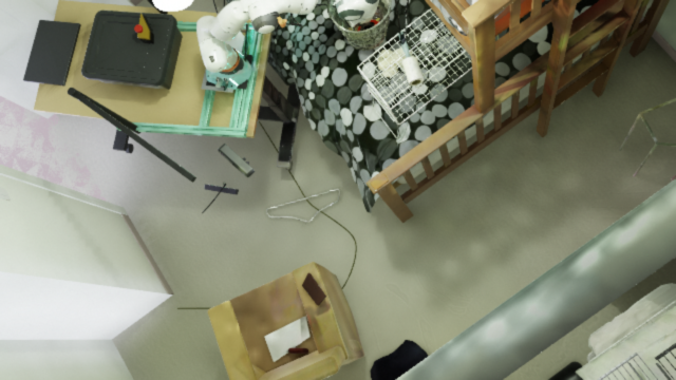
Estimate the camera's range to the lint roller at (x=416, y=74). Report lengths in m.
2.86 metres

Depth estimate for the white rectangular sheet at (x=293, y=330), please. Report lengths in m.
3.52 metres

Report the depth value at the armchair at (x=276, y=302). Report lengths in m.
3.58 metres

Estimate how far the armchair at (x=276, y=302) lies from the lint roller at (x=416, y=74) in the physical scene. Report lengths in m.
1.39 metres

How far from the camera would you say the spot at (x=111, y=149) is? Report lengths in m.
4.46 metres

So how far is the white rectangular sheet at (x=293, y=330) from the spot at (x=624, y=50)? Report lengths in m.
2.32 metres

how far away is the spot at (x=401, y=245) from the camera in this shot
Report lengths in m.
3.95 metres

